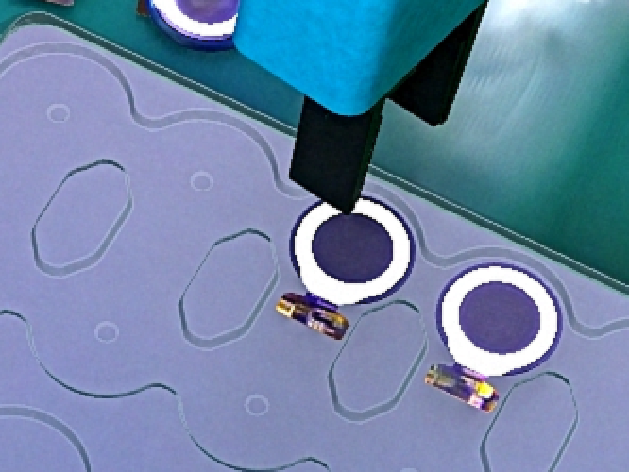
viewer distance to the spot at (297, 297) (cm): 91
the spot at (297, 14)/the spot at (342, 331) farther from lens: spot at (342, 331)
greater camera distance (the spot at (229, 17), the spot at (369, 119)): spot at (229, 17)
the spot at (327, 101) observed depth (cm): 76
